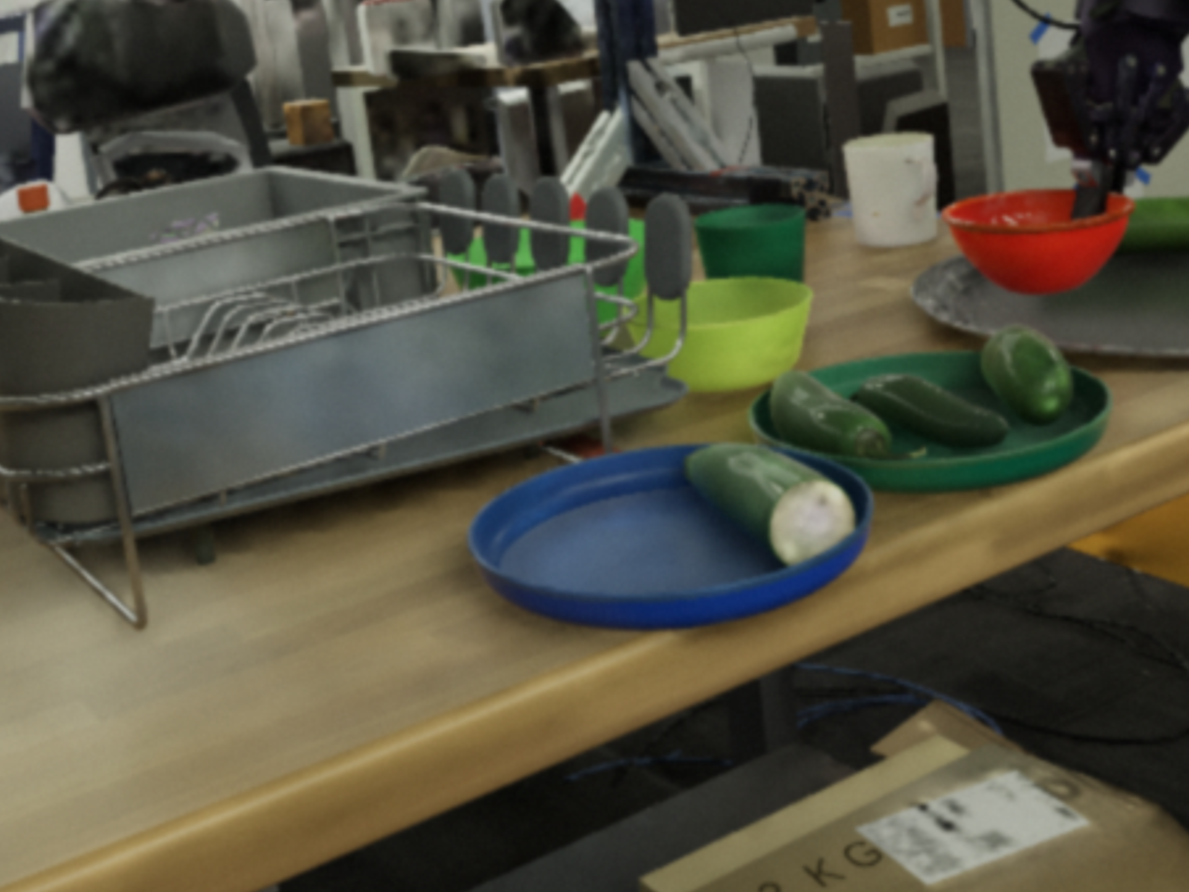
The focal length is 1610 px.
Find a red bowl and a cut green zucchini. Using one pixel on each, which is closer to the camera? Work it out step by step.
Red bowl: pixel (1035, 259), depth ~ 95.2 cm
Cut green zucchini: pixel (814, 509), depth ~ 69.2 cm
Depths: 69.2 < 95.2
Closer to the camera: cut green zucchini
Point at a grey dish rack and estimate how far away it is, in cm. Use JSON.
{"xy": [335, 377], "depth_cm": 76.4}
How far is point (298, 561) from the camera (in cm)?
79.5
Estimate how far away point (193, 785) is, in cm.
58.9
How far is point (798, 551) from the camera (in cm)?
69.2
